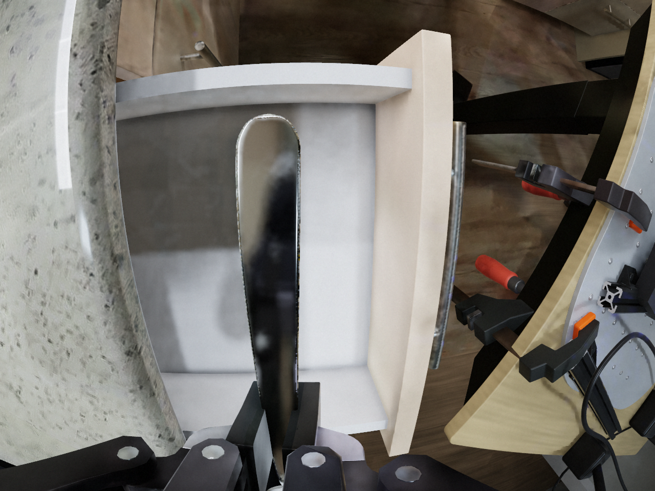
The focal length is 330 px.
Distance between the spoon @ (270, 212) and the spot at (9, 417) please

~27.3 cm.

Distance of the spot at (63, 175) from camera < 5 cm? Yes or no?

No.

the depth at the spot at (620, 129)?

~23.8 cm.

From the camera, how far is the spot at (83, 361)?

~13.1 cm.

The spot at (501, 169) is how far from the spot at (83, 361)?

~44.8 cm.

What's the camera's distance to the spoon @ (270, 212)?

~6.7 cm.

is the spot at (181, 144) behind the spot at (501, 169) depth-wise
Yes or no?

No.

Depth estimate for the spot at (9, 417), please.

~13.5 cm.

